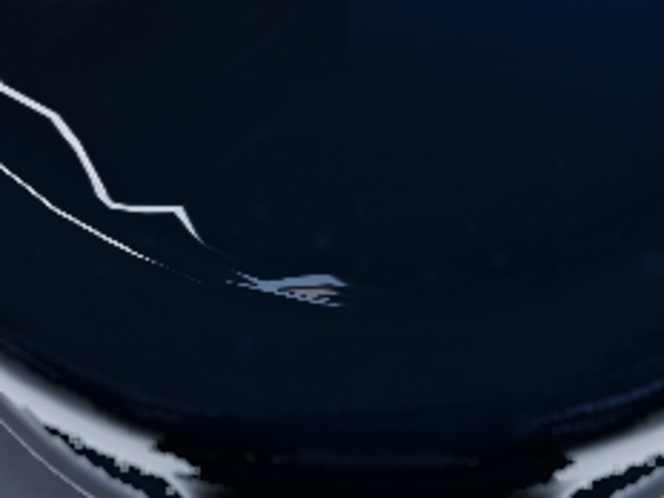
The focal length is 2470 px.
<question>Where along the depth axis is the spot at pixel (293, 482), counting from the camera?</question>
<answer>~16.3 centimeters</answer>
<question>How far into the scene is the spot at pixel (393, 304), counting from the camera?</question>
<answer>~16.0 centimeters</answer>
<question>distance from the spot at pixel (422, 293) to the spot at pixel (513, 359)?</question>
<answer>~0.7 centimeters</answer>
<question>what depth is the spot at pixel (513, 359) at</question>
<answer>~15.9 centimeters</answer>
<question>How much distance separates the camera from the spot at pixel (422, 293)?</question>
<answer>~16.0 centimeters</answer>
